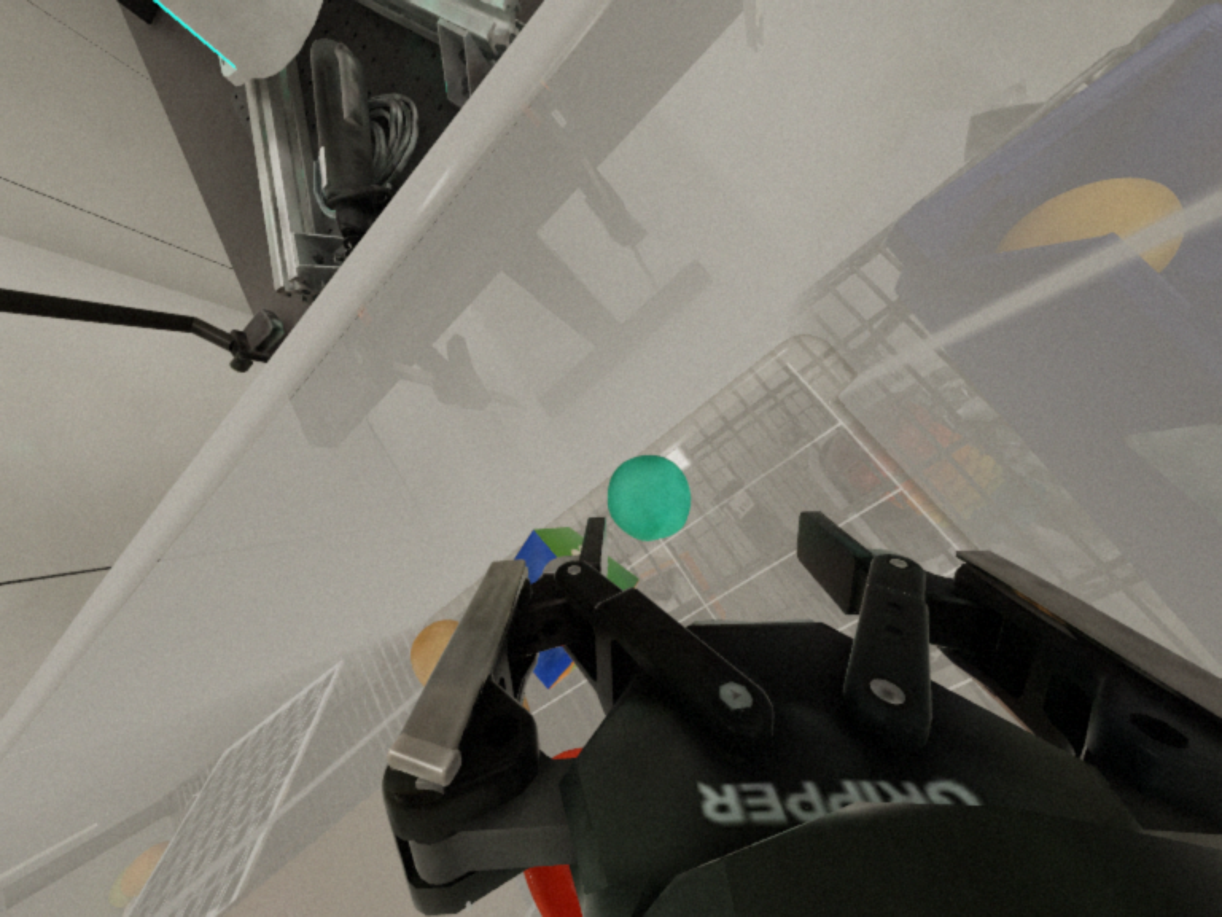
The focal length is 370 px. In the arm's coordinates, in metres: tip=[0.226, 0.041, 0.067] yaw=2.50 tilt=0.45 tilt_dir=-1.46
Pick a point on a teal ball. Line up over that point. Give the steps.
Teal ball: pixel (656, 491)
Going straight down, the gripper lands at: (720, 501)
Offset right in the image ≈ -0.038 m
Offset up in the image ≈ 0.011 m
Image right, in the arm's axes = (cos(yaw), sin(yaw)) = (cos(2.50), sin(2.50)) = (-0.801, 0.598)
Image up, in the arm's axes = (-sin(yaw), cos(yaw)) = (-0.598, -0.801)
Move = offset right * image right + offset up * image up = -0.038 * (-0.801, 0.598) + 0.011 * (-0.598, -0.801) = (0.024, -0.032) m
Target = tip + move = (0.226, 0.041) + (0.024, -0.032) = (0.250, 0.009) m
Distance to move = sqrt(0.024^2 + (-0.032)^2) = 0.040 m
Lined up to begin with (within 0.02 m)? 0.040 >= 0.02, so no
